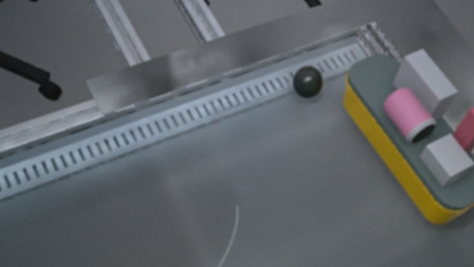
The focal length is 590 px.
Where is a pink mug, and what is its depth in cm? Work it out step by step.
Pixel: (411, 108)
Opposite edges: (392, 92), (425, 137)
Size in pixels = √((425 - 392)² + (137 - 92)²) = 56 px
Real size ≈ 6.5 cm
Distance = focal length × real size / size in pixels = 590 × 6.5 / 56 = 68.5 cm
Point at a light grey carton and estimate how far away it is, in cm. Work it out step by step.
Pixel: (441, 161)
Opposite edges: (432, 142), (461, 178)
Size in pixels = √((461 - 432)² + (178 - 142)²) = 46 px
Real size ≈ 5.3 cm
Distance = focal length × real size / size in pixels = 590 × 5.3 / 46 = 68.0 cm
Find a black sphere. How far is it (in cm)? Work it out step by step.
Pixel: (312, 84)
Opposite edges: (297, 93), (319, 71)
Size in pixels = √((319 - 297)² + (93 - 71)²) = 31 px
Real size ≈ 4.0 cm
Distance = focal length × real size / size in pixels = 590 × 4.0 / 31 = 76.1 cm
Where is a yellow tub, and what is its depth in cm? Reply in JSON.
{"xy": [430, 212], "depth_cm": 71.0}
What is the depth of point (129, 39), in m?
0.806
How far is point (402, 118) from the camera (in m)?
0.681
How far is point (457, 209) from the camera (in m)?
0.680
